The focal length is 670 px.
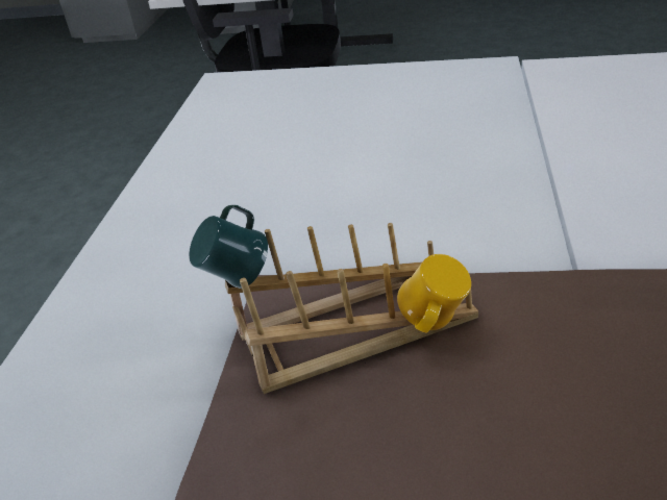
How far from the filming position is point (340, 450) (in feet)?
2.443

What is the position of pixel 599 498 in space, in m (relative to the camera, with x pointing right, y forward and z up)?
(0.264, 0.667, -0.247)

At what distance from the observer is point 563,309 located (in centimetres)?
88.6

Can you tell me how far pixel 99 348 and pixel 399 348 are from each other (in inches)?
16.17

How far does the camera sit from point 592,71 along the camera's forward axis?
1.462 meters

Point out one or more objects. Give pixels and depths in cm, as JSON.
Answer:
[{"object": "yellow cup", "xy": [440, 284], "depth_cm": 80.0}, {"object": "wooden peg rack", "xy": [270, 333], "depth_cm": 78.1}, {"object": "dark green cup", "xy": [236, 246], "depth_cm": 79.9}]

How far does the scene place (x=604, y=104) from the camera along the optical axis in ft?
4.362

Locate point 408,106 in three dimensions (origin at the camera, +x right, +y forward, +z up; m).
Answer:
(0.159, 1.436, 0.306)

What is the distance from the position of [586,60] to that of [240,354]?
1089 millimetres

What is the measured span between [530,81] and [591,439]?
935mm

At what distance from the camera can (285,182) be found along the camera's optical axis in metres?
1.232

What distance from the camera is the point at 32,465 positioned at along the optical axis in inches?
30.49

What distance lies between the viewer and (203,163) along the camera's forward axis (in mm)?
1327

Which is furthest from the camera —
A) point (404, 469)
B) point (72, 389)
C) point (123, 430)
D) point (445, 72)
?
point (445, 72)

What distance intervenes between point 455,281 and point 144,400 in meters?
0.412

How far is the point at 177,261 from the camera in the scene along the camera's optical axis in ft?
3.501

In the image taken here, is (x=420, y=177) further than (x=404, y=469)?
Yes

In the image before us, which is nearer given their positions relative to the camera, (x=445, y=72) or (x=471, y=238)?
(x=471, y=238)
